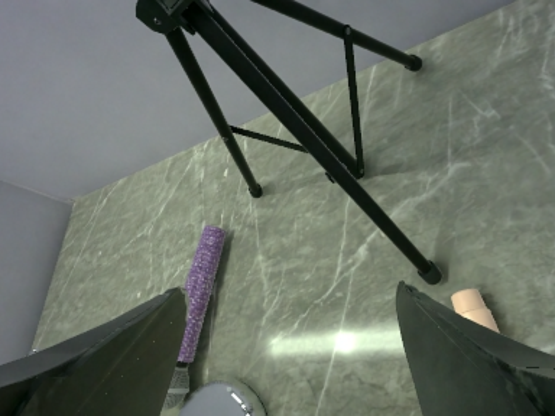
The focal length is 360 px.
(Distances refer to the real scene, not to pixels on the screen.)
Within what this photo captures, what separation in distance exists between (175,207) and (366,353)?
1.416 feet

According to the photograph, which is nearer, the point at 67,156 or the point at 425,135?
the point at 425,135

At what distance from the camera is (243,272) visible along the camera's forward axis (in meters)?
0.504

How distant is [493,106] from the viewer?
368 mm

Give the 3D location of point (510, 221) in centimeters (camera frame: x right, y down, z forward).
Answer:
(22.3, 1.3, 31.9)

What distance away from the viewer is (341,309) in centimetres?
39.4

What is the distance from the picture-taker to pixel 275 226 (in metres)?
0.499

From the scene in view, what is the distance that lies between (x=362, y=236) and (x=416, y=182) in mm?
88

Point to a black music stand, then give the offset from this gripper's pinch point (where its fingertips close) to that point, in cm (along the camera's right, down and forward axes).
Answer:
[201,12], offset (-5.2, -14.6, 9.0)

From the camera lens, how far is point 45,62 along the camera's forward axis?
1.752ft

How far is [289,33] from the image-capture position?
463mm

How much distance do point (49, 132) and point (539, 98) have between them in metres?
0.756

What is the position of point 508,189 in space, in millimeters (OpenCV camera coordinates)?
(228, -18, 330)

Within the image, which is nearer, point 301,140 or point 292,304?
point 301,140

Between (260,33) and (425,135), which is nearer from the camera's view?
(425,135)

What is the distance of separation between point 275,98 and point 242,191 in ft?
1.068

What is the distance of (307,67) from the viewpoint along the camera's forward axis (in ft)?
1.676

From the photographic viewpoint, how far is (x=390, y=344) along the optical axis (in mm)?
348
